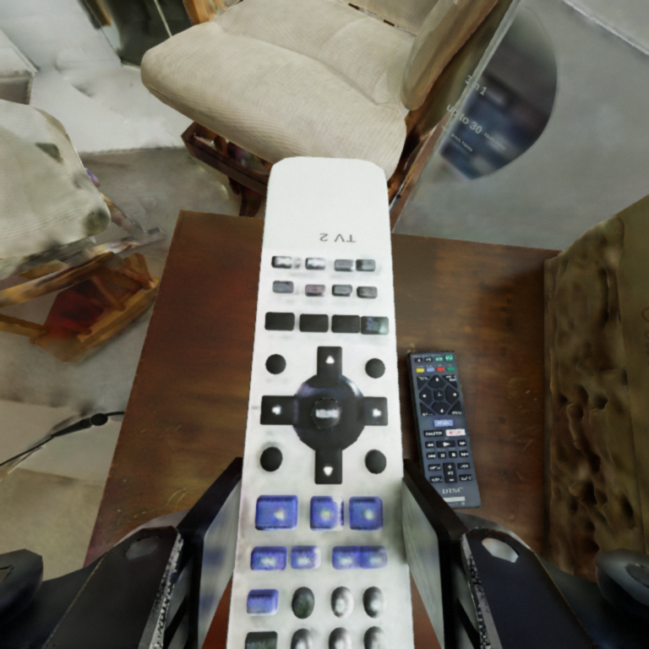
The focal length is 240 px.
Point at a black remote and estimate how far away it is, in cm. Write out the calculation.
Position in the image: (434, 384)
Opposite edges: (414, 435), (467, 426)
Size in pixels = sqrt((467 - 414)^2 + (435 - 426)^2) = 54 px
Real size: about 4.6 cm
Distance = focal length * real size / size in pixels = 240 * 4.6 / 54 = 20.4 cm
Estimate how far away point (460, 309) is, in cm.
25.7
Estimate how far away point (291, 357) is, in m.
0.077
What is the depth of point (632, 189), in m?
0.313
